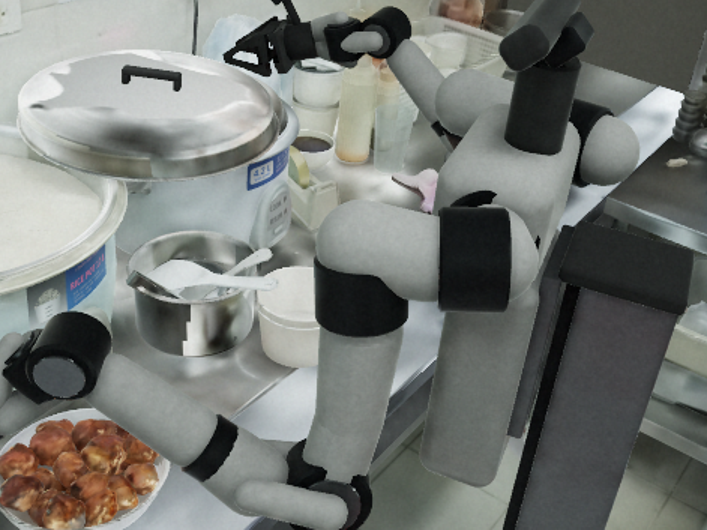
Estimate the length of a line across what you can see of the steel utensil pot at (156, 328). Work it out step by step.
Physical size ≈ 17.5 cm
Opposite edges: (135, 321), (252, 323)
Apparent size = √((252 − 135)² + (323 − 321)²) = 117 px
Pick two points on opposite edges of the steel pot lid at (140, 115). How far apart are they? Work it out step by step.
Physical size ≈ 38.1 cm
Opposite edges: (18, 115), (277, 115)
Apparent size = 277 − 18 = 259 px
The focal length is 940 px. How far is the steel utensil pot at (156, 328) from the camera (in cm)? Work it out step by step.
Depth = focal length × physical size / apparent size = 940 × 17.5 / 117 = 140.6 cm
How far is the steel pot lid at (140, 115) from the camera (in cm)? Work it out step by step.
Depth = focal length × physical size / apparent size = 940 × 38.1 / 259 = 138.3 cm
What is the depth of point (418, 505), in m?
2.269
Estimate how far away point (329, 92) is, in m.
2.023
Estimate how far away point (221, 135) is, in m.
1.377
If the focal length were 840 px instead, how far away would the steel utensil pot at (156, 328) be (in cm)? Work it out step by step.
Depth = focal length × physical size / apparent size = 840 × 17.5 / 117 = 125.6 cm
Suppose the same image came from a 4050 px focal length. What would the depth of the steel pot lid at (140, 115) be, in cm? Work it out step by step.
Depth = focal length × physical size / apparent size = 4050 × 38.1 / 259 = 595.8 cm
